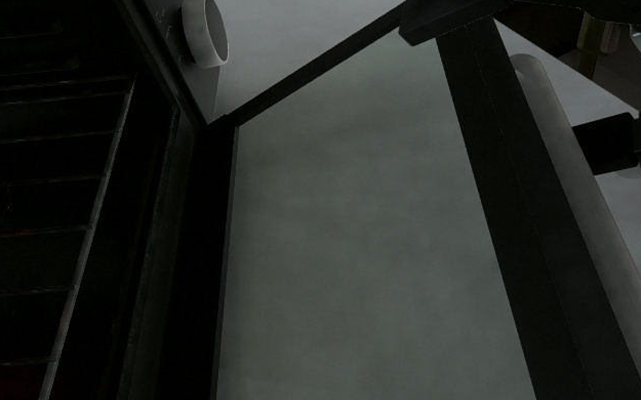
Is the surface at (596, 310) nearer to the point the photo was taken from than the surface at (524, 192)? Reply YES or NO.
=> YES
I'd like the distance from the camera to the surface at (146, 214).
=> Maybe 0.315 m.
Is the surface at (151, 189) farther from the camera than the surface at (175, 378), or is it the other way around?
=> My answer is the surface at (151, 189).
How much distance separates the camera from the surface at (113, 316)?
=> It's 0.276 m away.
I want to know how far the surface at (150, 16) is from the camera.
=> The depth is 0.316 m.
